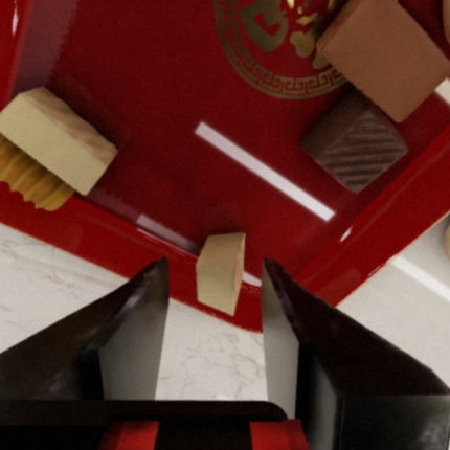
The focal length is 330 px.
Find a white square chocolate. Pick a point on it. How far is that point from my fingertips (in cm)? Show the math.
Where the fingertips would meet: at (215, 295), depth ≈ 13.6 cm
White square chocolate: at (226, 261), depth ≈ 13.2 cm
Forward = object depth - fingertip depth = 13.2 - 13.6 = -0.4 cm
Right of the fingertips ≈ 0.4 cm
Down from the fingertips ≈ -1.4 cm
Distance = √(forward² + right² + down²) = √((-0.4)² + 0.4² + (-1.4)²) = 1.5 cm
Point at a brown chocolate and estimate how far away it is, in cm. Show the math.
Location: (390, 63)
Opposite edges: (341, 10), (427, 96)
Span in pixels = √((427 - 341)² + (96 - 10)²) = 122 px
Actual span ≈ 3.7 cm
Depth = focal length · actual span / span in pixels = 330 · 3.7 / 122 = 10.0 cm
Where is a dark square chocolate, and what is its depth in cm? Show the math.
Location: (357, 124)
Opposite edges: (328, 172), (385, 115)
Span in pixels = √((385 - 328)² + (172 - 115)²) = 81 px
Actual span ≈ 2.7 cm
Depth = focal length · actual span / span in pixels = 330 · 2.7 / 81 = 11.0 cm
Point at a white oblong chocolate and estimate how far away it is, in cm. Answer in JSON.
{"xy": [38, 128], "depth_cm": 10.7}
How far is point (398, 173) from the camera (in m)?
0.13
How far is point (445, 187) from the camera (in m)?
0.12
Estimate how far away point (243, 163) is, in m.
0.13
